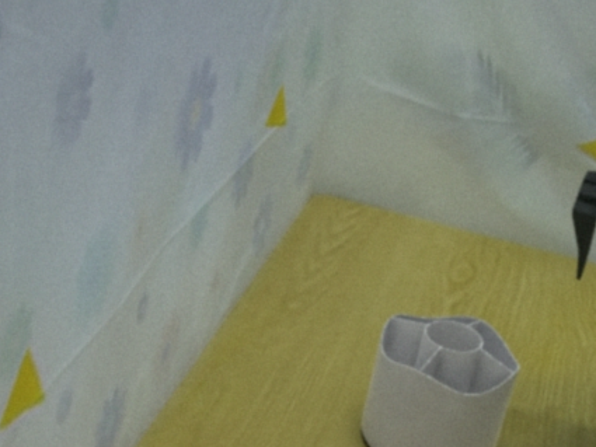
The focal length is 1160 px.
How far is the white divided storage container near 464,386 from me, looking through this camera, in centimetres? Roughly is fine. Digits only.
101
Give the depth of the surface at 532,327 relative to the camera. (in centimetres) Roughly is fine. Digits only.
129
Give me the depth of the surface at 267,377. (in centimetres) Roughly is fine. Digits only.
111
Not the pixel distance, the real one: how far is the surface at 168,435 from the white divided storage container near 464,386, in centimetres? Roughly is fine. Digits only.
26
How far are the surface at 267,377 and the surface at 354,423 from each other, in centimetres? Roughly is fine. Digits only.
10
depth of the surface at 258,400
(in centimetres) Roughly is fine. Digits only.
108
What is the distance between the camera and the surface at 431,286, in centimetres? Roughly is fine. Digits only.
133
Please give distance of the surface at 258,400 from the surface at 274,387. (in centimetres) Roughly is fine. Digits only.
3
